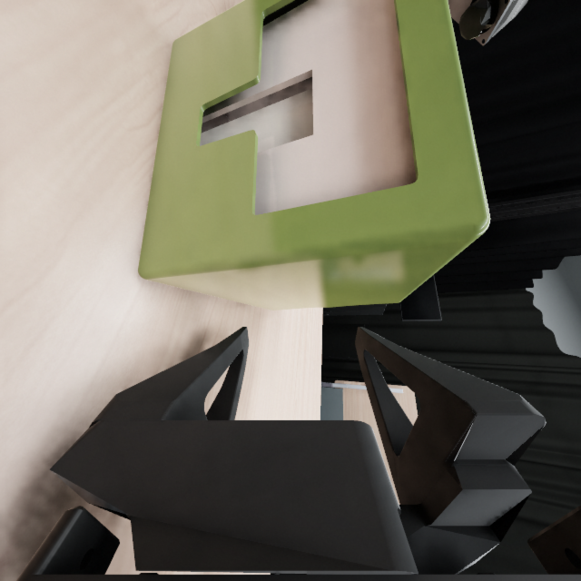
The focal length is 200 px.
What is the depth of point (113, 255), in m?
0.082
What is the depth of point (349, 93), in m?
0.077
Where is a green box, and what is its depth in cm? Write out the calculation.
Pixel: (300, 159)
Edge pixels: (155, 155), (478, 155)
Span in pixels = 478 - 155 = 323 px
Real span: about 12.7 cm
Distance = focal length * real span / span in pixels = 200 * 12.7 / 323 = 7.9 cm
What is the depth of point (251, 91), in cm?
9.6
